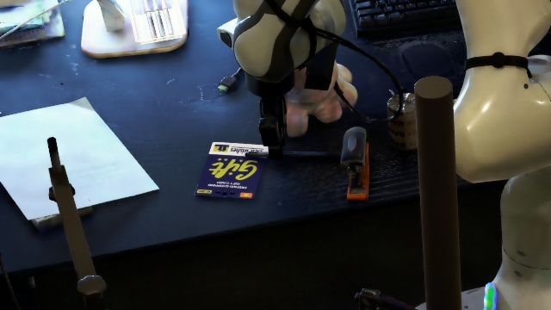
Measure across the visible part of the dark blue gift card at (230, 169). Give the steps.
Real size ≈ 9.1 cm
Edge pixels: (204, 168), (262, 172)
Size in pixels = √((262 − 204)² + (172 − 168)²) = 58 px
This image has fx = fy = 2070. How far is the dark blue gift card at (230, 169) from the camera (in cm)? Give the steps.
Distance from the camera = focal length × real size / size in pixels = 2070 × 9.1 / 58 = 324.8 cm
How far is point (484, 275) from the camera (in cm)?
403.8
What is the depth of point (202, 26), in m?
3.511
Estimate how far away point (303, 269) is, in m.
4.103
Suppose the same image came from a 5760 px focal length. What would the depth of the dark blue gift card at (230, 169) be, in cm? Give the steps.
Distance from the camera = focal length × real size / size in pixels = 5760 × 9.1 / 58 = 903.7 cm
